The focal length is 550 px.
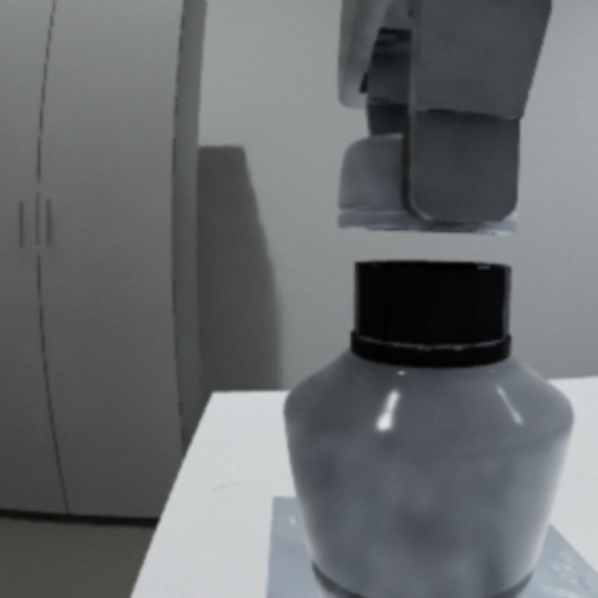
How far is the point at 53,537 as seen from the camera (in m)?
1.647

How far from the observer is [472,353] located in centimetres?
10.3

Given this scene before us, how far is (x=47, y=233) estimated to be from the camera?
1.602 meters

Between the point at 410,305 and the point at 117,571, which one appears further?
the point at 117,571

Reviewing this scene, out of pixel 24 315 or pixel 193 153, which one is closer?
pixel 24 315

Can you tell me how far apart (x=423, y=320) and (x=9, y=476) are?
6.615 feet

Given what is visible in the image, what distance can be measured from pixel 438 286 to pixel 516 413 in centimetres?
2.8

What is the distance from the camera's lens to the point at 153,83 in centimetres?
158.5

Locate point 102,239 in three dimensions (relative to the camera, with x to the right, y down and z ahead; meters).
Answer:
(-0.607, -0.182, 1.634)

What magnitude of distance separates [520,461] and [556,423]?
13 millimetres

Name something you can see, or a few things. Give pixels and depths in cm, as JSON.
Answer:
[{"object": "white bottle", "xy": [451, 531], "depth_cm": 9.2}]

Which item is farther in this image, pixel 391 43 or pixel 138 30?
pixel 138 30

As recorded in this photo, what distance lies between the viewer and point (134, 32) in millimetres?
1565

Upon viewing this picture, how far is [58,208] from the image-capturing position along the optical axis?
1620 millimetres

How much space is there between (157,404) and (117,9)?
4.127 ft

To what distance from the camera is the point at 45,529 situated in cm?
169.9

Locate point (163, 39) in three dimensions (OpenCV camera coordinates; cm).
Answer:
(-44.1, -80.0, 157.0)

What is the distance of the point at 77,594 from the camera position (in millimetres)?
1342
